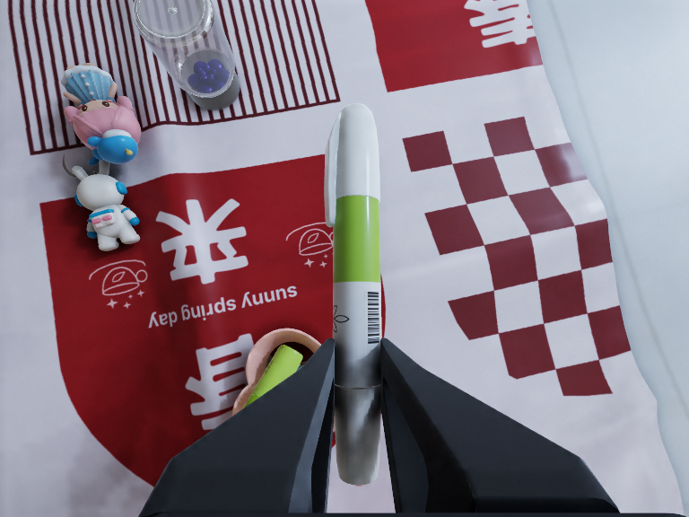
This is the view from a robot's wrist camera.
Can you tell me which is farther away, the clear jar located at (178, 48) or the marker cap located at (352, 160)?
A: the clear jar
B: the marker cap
A
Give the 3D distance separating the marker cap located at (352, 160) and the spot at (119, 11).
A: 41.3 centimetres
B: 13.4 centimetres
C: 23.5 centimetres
C
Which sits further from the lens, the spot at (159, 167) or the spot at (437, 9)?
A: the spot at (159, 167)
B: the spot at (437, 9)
B
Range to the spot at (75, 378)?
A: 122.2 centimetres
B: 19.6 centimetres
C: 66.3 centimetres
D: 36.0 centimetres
B
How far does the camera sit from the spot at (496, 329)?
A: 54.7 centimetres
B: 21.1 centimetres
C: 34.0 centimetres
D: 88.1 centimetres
B
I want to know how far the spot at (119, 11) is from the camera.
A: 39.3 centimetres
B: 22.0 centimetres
B
